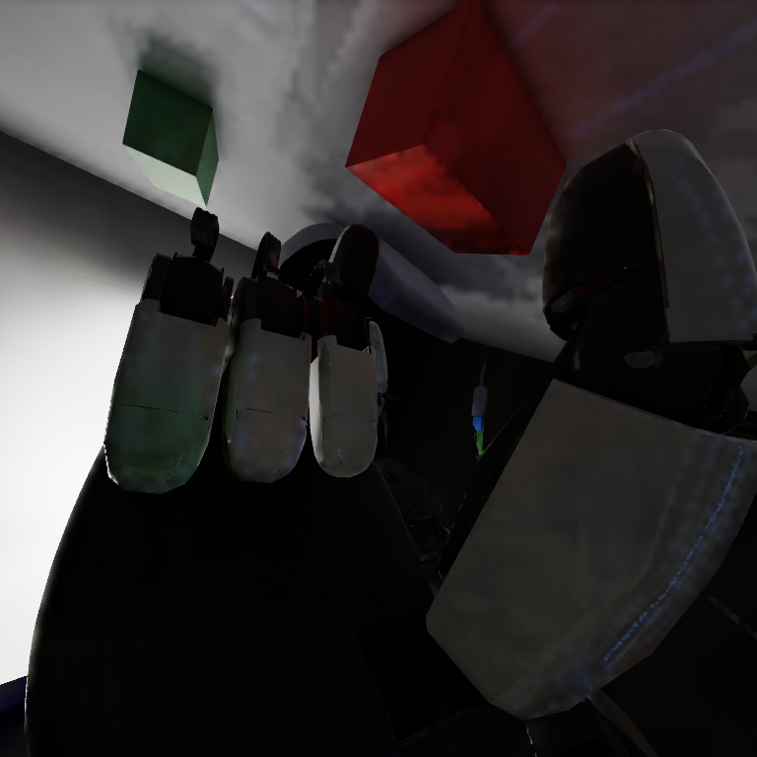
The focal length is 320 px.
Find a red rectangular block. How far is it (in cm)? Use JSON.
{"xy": [455, 100], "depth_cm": 6.9}
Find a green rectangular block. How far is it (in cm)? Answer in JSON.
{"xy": [172, 160], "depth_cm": 14.0}
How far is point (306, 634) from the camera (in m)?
0.064
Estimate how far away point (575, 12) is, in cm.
6.2
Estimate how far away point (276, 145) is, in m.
0.154
